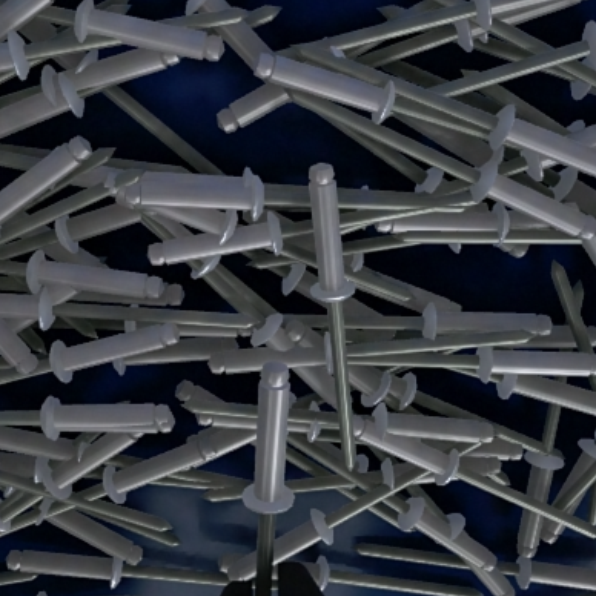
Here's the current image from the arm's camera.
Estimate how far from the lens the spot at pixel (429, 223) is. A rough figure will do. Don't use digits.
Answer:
Twelve centimetres
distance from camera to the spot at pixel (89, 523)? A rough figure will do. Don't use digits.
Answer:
Fourteen centimetres
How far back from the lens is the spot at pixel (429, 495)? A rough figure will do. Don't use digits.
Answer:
Fifteen centimetres
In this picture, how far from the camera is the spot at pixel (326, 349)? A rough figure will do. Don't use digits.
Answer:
Thirteen centimetres
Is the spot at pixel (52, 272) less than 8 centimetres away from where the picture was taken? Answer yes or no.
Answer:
No
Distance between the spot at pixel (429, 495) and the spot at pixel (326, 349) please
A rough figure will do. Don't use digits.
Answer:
Four centimetres
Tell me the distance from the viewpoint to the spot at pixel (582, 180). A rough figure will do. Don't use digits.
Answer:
Thirteen centimetres
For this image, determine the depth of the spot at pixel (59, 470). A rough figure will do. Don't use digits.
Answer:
Thirteen centimetres
